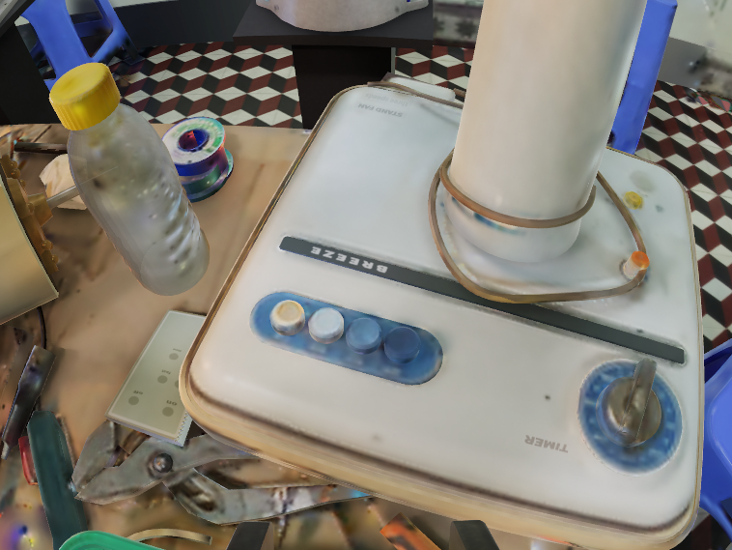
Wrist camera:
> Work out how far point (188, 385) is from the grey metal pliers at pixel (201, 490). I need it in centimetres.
about 6.2cm
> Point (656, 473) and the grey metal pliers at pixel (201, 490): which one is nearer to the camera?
point (656, 473)
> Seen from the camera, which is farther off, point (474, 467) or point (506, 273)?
point (506, 273)
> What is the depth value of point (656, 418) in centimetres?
about 21.3cm
